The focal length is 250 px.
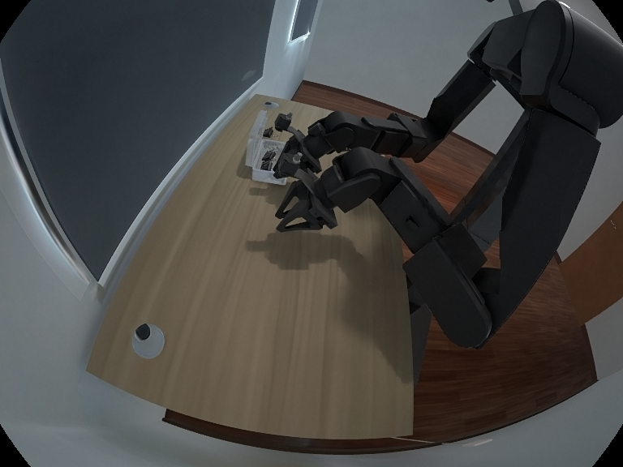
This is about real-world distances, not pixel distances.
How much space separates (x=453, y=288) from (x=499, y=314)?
77 mm

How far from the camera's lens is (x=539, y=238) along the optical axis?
0.198 metres

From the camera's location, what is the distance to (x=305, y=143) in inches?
19.54

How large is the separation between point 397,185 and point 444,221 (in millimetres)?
100

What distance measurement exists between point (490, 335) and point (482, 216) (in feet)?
0.856

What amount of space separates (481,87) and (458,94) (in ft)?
0.211

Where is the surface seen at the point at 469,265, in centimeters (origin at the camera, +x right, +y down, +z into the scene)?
(21.6, 4.4, 29.7)

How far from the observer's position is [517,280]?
8.99 inches

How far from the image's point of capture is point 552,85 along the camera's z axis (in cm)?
12.8

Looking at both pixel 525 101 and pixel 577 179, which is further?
pixel 525 101

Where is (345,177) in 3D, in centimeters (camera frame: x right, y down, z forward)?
(5.6, -9.2, 40.6)

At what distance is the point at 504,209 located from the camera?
23.8 cm

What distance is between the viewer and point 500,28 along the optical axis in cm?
26.4

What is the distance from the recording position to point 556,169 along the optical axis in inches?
6.48

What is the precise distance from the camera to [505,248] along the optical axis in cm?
23.7

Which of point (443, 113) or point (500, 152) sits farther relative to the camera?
point (443, 113)

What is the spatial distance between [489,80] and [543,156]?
0.413 meters

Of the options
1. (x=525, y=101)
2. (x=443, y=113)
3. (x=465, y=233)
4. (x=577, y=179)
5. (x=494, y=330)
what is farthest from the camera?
(x=443, y=113)

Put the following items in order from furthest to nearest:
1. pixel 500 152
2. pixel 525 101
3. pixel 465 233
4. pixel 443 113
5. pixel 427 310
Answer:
1. pixel 427 310
2. pixel 443 113
3. pixel 500 152
4. pixel 465 233
5. pixel 525 101

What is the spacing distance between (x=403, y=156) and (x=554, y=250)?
1.550ft

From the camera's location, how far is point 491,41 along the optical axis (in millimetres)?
313

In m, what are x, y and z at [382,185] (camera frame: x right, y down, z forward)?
(0.113, -0.077, 0.386)

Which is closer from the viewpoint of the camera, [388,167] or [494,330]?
[494,330]
